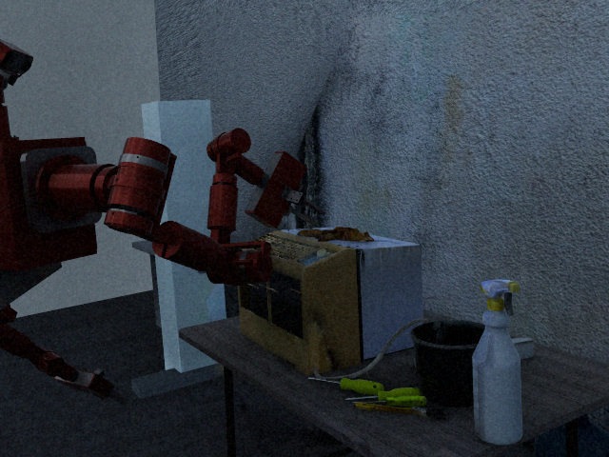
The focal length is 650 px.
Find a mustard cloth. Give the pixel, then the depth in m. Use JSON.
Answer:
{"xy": [321, 237], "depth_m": 1.573}

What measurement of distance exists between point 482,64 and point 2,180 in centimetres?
170.2

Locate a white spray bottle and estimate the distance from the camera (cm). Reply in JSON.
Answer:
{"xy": [494, 344], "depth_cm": 107.4}

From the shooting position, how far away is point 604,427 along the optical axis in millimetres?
2016

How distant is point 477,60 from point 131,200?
1656mm

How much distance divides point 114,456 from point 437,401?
5.633 feet

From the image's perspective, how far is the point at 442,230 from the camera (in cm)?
253.2

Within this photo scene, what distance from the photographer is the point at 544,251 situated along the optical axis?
2.14 meters

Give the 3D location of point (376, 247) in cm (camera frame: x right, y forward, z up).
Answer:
(16.4, 148.6, -4.2)

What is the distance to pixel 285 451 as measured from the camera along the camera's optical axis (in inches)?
98.41

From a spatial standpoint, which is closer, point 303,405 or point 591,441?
point 303,405

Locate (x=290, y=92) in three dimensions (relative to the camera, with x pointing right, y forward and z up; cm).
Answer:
(-7.2, 336.9, 70.3)

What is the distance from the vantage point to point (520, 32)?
2.13 m

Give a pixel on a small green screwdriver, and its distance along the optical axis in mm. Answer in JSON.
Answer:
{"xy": [417, 403], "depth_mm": 1237}

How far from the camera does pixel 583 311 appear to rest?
2037mm

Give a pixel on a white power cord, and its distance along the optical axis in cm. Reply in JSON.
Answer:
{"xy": [335, 378], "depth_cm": 138.0}

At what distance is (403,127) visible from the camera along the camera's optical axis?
2.66 m

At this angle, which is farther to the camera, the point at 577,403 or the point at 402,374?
the point at 402,374

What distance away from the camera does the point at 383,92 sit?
274.7 centimetres

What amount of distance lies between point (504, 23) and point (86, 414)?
2.36 metres

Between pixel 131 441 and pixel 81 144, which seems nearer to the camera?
pixel 81 144
